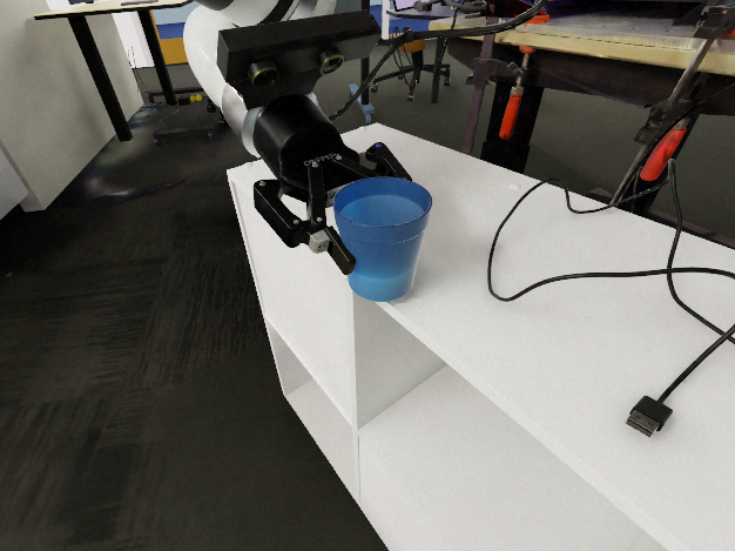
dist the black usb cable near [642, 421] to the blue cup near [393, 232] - 18.1 cm
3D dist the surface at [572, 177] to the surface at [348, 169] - 180.7 cm
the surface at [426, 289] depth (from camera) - 33.7 cm
